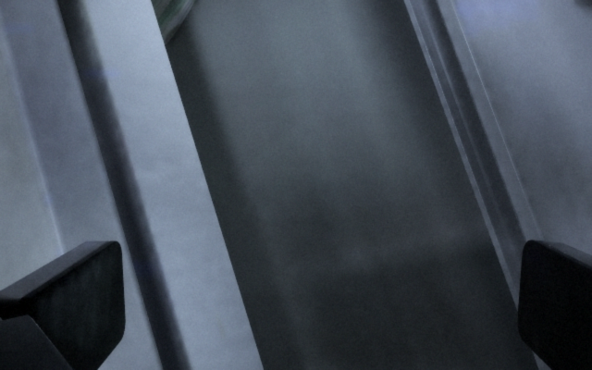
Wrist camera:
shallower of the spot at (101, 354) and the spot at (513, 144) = spot at (101, 354)
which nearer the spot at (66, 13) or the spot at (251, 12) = spot at (66, 13)
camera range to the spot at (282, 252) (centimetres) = 43
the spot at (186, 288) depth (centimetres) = 30
